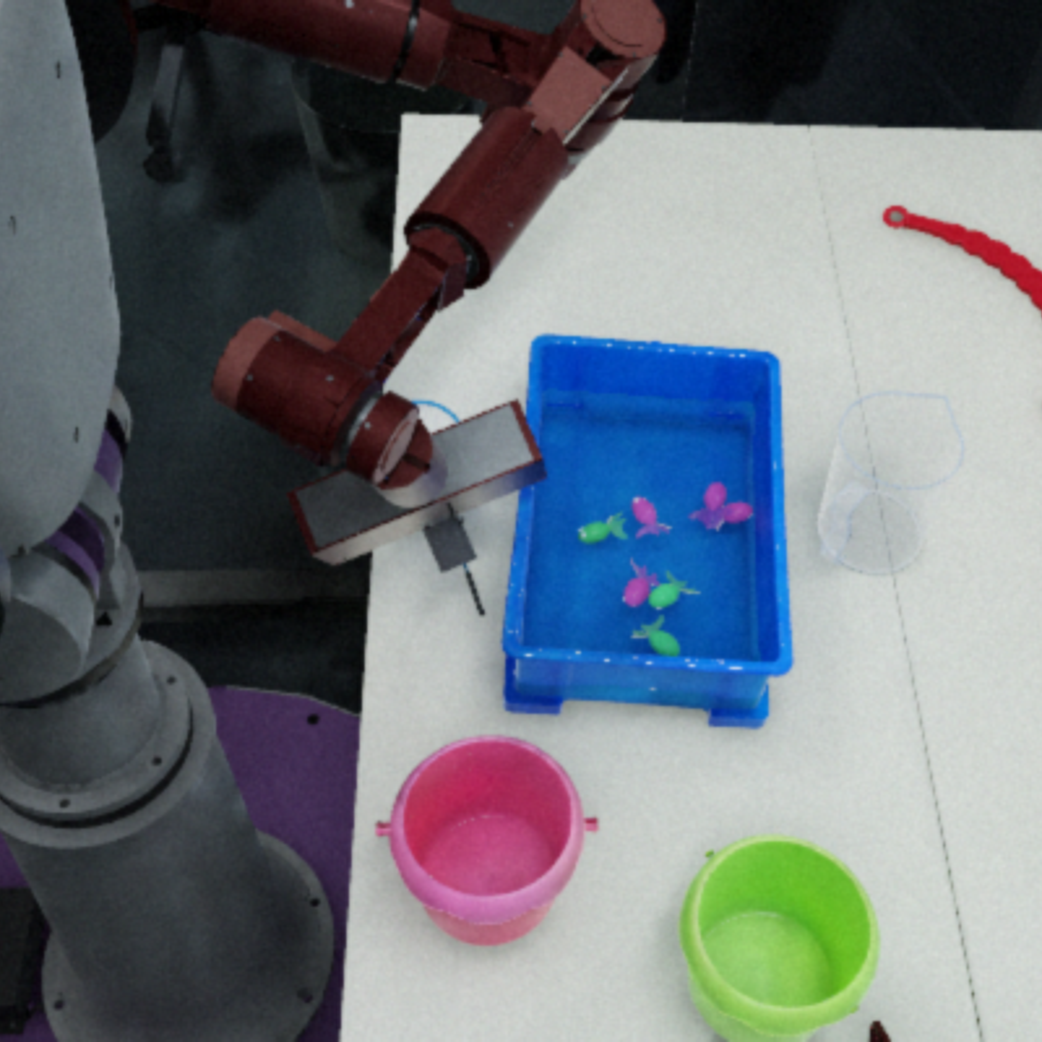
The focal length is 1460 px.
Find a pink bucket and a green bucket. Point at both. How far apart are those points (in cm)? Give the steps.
Pink bucket: at (478, 868), depth ≈ 96.9 cm
Green bucket: at (774, 965), depth ≈ 94.6 cm
Difference in the image plane ≈ 20.3 cm
Depth difference = 96.9 − 94.6 = 2.3 cm
Total distance = √(difference in the image plane² + depth difference²) = √(20.3² + 2.3²) = 20.4 cm
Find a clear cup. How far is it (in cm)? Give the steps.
Pixel: (855, 530)
Edges: (870, 575), (912, 393)
Span in pixels = √((912 − 870)² + (575 − 393)²) = 187 px
Real span ≈ 14.4 cm
Distance from the camera = focal length × real span / span in pixels = 1460 × 14.4 / 187 = 112.4 cm
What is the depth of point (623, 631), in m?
1.089
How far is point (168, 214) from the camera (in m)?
2.334
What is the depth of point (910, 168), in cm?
143.8
